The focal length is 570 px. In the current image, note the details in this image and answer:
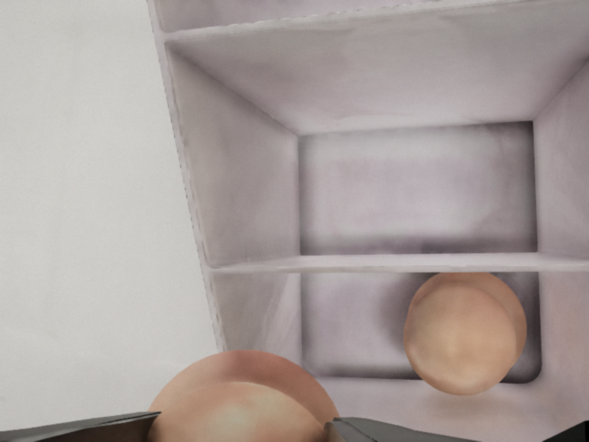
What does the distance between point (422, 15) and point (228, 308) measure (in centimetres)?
8.7

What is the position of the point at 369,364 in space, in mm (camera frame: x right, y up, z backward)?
(29, -55, -219)

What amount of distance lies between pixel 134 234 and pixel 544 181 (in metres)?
0.164

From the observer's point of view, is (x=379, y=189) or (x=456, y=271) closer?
(x=456, y=271)

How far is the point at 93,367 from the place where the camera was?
0.823ft

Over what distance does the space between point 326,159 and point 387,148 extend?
0.024 m

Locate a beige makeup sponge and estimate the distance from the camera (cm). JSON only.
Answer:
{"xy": [472, 315], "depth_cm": 16.3}

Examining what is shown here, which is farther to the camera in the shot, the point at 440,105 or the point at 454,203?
the point at 454,203

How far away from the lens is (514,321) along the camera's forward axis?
18.5cm

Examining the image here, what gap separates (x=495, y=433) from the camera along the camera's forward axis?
0.505 ft

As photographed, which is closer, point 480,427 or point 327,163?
point 480,427

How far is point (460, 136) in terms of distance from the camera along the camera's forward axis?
214 mm

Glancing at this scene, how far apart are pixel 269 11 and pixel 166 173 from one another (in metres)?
0.085

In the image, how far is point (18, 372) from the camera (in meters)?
0.260

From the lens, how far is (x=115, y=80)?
25.3cm

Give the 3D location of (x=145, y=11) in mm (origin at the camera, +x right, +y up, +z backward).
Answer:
(-65, 92, -251)

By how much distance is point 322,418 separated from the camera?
0.102m

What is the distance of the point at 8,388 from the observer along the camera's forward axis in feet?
0.855
